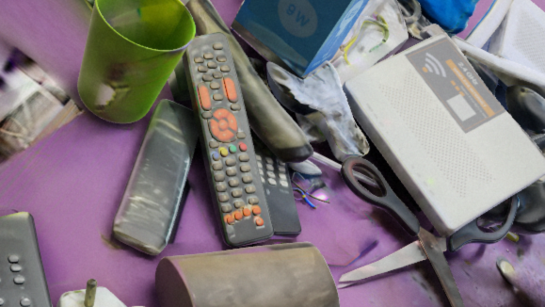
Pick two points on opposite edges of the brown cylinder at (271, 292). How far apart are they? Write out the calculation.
True size ≈ 12.4 cm
Opposite edges: (161, 306), (335, 285)
Size in the image = √((335 - 161)² + (306 - 285)²) = 175 px
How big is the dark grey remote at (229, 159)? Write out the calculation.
True size ≈ 18.1 cm
Opposite edges: (200, 35), (250, 244)
Size in the image = √((250 - 200)² + (244 - 35)²) = 215 px
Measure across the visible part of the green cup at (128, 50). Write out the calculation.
True size ≈ 6.9 cm
Opposite edges: (85, 42), (178, 60)
Size in the image = √((178 - 85)² + (60 - 42)²) = 95 px
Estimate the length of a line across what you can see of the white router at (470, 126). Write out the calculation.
True size ≈ 17.6 cm
Opposite edges: (415, 45), (515, 192)
Size in the image = √((515 - 415)² + (192 - 45)²) = 178 px
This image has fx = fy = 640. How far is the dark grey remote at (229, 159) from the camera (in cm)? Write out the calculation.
Distance from the camera = focal length · true size / size in the image = 640 · 18.1 / 215 = 53.9 cm
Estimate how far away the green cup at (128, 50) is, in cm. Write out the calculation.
Distance from the camera = focal length · true size / size in the image = 640 · 6.9 / 95 = 46.5 cm
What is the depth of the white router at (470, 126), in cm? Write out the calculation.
Distance from the camera = focal length · true size / size in the image = 640 · 17.6 / 178 = 63.3 cm
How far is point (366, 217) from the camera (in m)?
0.588
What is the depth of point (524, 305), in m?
0.619
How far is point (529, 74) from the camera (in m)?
0.661
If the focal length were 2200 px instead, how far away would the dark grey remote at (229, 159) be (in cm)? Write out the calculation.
Distance from the camera = focal length · true size / size in the image = 2200 · 18.1 / 215 = 185.2 cm
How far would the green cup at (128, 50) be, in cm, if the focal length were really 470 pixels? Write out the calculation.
Distance from the camera = focal length · true size / size in the image = 470 · 6.9 / 95 = 34.1 cm
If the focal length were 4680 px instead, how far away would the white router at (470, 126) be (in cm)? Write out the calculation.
Distance from the camera = focal length · true size / size in the image = 4680 · 17.6 / 178 = 462.7 cm
